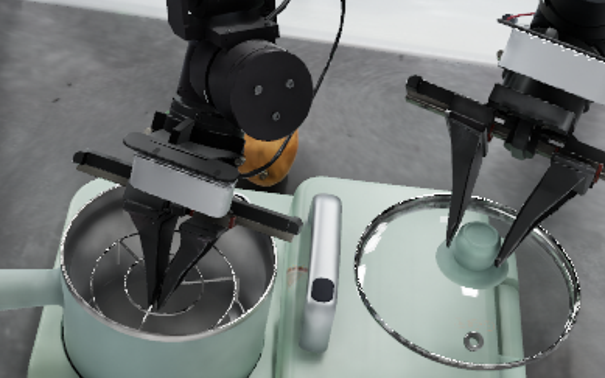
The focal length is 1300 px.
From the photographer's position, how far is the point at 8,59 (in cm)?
129.6

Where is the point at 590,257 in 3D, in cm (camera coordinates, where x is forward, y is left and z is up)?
(119.6, -26.4, -6.3)

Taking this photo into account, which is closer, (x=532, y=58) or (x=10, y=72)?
(x=532, y=58)

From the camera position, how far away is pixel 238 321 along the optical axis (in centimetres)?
90.7

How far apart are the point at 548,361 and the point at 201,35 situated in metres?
0.43

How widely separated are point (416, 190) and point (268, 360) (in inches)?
8.17

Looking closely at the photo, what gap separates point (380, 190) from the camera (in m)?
1.09

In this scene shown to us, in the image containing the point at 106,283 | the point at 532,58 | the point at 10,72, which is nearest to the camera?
the point at 532,58

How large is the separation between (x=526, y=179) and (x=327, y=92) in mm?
219

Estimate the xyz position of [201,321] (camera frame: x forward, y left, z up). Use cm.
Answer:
(101.4, 7.9, -10.3)

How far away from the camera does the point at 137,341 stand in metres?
0.89

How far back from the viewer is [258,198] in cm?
111.7

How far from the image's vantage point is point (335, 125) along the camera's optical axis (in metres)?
1.28

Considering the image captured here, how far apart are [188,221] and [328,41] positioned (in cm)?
50.3

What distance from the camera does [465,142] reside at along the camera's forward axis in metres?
0.86

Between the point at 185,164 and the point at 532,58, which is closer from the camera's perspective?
the point at 532,58

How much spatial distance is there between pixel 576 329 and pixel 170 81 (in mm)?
468

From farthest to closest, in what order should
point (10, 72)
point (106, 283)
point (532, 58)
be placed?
point (10, 72)
point (106, 283)
point (532, 58)

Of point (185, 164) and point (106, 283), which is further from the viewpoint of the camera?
point (106, 283)

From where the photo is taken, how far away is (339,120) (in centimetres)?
129.1

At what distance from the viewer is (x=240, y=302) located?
1031 millimetres

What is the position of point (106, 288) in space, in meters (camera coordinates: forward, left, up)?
(1.026, 0.155, -0.079)

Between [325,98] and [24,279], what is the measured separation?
1.528 ft
